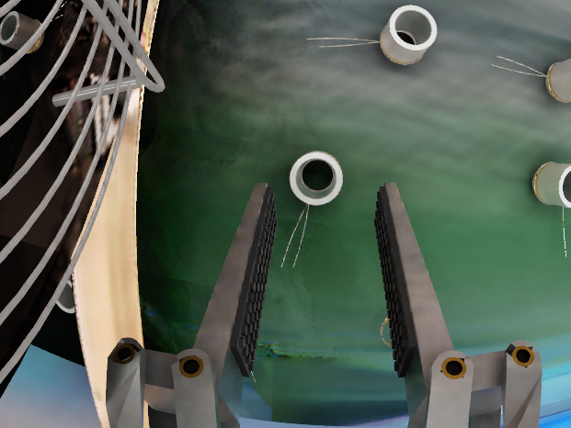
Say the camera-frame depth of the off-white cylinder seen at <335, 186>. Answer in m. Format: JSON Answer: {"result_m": 0.162}
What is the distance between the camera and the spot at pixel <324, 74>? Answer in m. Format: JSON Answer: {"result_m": 0.185}
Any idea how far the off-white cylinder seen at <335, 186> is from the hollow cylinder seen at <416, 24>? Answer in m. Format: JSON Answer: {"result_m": 0.097}
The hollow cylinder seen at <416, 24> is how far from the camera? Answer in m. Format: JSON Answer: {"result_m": 0.157}
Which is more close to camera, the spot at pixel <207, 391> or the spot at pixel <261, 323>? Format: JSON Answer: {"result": "spot at pixel <207, 391>"}
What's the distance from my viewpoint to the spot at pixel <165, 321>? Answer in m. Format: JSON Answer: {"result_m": 0.220}
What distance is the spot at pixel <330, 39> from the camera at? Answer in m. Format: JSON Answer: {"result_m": 0.181}
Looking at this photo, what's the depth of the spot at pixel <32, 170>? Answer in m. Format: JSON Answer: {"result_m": 0.100}
